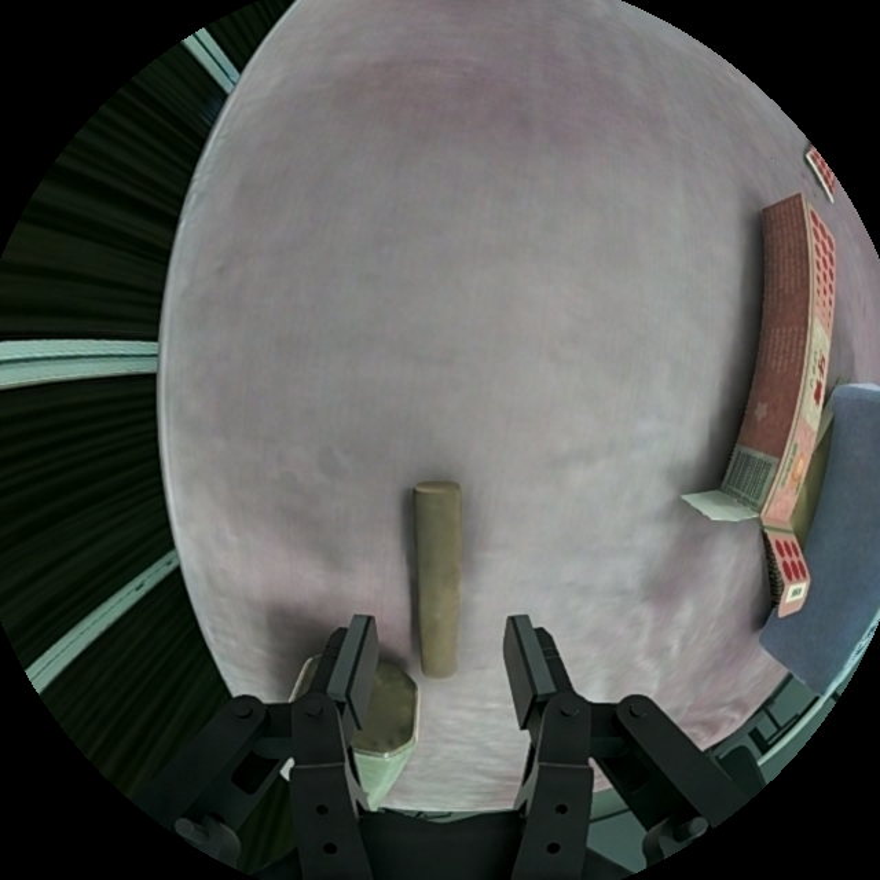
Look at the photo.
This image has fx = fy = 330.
Prompt: Jaw opening for the brown wooden stick (inches)?
Response: 0.7 inches.

Prompt: What depth does the camera see the brown wooden stick at?
[1] 4.4 inches
[2] 2.5 inches
[3] 1.4 inches
Response: [1]

